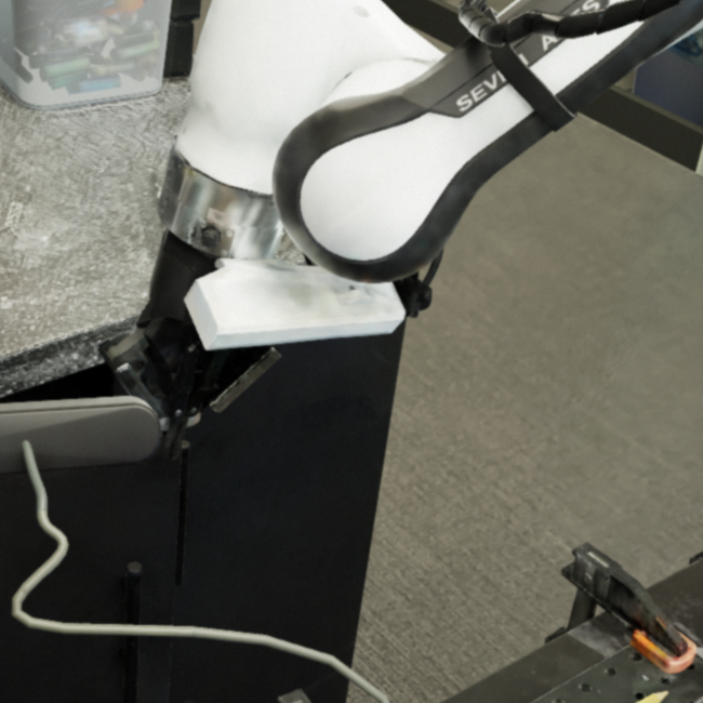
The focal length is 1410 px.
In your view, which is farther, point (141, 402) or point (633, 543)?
point (633, 543)

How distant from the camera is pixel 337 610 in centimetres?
150.5

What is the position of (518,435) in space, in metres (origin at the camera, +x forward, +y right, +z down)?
(2.448, 0.290, 0.146)

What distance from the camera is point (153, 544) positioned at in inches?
41.83

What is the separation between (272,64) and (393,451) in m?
1.62

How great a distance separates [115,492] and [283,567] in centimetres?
40.3

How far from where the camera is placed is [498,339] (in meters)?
2.69

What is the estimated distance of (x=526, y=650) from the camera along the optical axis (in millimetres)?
2025

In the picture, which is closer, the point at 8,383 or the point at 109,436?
the point at 109,436

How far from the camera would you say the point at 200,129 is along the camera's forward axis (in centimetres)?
82.2

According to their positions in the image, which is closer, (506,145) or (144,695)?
(506,145)

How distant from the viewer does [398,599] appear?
2.08 metres

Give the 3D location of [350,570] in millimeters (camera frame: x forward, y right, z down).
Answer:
(1482, -1, 231)

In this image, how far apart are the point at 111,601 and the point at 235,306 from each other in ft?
1.23

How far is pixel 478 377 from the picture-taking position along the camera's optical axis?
257.8 cm

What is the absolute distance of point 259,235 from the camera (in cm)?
84.5
